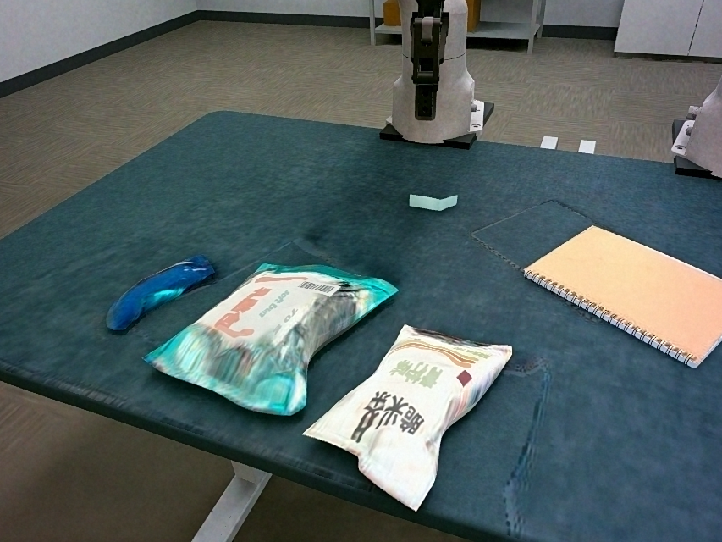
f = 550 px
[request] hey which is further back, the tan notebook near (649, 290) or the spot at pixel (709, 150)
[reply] spot at pixel (709, 150)
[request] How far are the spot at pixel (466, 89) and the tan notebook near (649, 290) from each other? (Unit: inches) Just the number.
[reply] 19.5
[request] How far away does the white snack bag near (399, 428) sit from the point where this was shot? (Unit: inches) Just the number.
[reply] 17.8
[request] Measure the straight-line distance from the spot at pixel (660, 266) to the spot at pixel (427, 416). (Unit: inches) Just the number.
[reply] 15.1
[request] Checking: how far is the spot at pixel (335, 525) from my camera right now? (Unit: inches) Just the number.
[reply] 47.5
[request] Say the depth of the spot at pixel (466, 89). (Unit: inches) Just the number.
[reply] 37.6
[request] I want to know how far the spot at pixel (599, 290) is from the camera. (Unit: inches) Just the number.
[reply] 24.8
